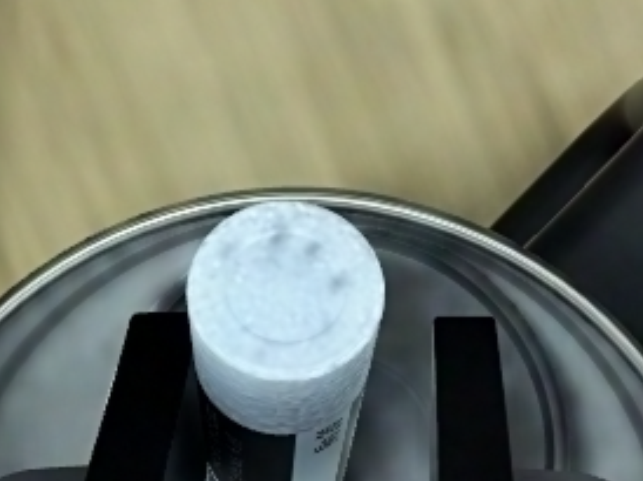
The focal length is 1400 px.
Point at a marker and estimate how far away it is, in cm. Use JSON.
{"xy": [259, 395], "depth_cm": 13.0}
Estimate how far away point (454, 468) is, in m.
0.131
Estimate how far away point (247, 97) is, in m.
0.250
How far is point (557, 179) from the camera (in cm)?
22.2
